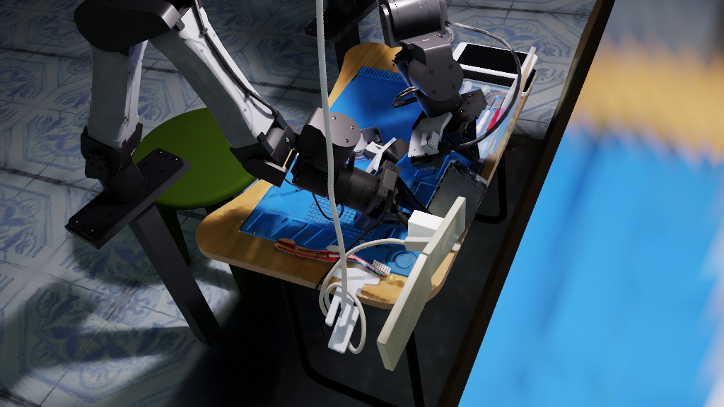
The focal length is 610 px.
Compute the depth of the red toothbrush at (293, 249) in camera coordinates. I need it in centimeters. Round it. -> 89
Which one is less deep in the scene, the white power cord at (326, 293) or the off-white rectangular panel at (416, 291)? -> off-white rectangular panel
I'd like the distance from the camera to point (371, 101). I need it in centimeters. Round it. -> 113
Compare the white clamp at (349, 311) with point (287, 393): which one is closer to the camera? -> white clamp at (349, 311)
If you stretched a string from point (371, 101) straight to the red toothbrush at (293, 249), how long would it be? I need it in centimeters. Round it. -> 37
Compute the depth of point (167, 74) in camera coordinates. I need it in centimeters. Round it. -> 214
Depth estimate for point (402, 25), please. I need it in centimeters. Round it. -> 81
